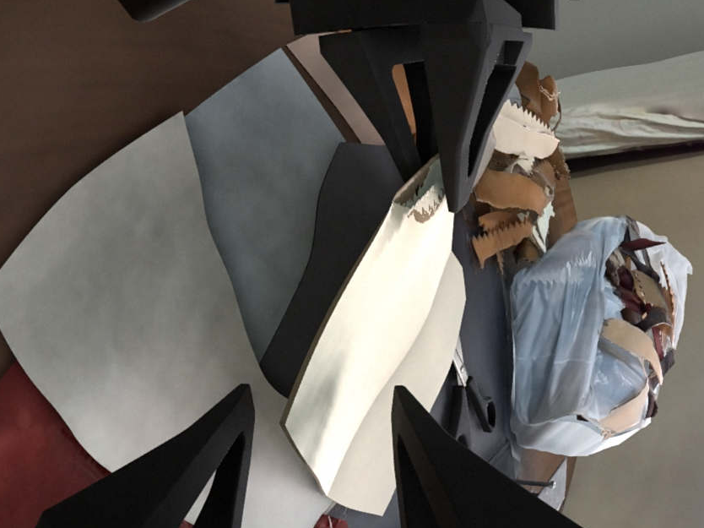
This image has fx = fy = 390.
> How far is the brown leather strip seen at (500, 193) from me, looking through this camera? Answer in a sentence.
I'd estimate 30.6 cm.
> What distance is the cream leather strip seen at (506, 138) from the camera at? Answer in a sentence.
The cream leather strip seen at (506, 138) sits about 32.6 cm away.
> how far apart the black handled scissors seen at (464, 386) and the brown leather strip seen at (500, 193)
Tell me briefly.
Close to 16.0 cm.
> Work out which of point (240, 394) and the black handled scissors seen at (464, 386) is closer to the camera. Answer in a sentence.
Point (240, 394) is nearer.
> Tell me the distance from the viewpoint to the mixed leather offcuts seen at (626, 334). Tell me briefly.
Roughly 27.3 cm.
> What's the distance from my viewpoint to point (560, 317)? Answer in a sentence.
It's about 31.1 cm away.
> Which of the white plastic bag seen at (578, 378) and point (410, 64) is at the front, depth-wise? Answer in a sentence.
Pretty sure it's point (410, 64).
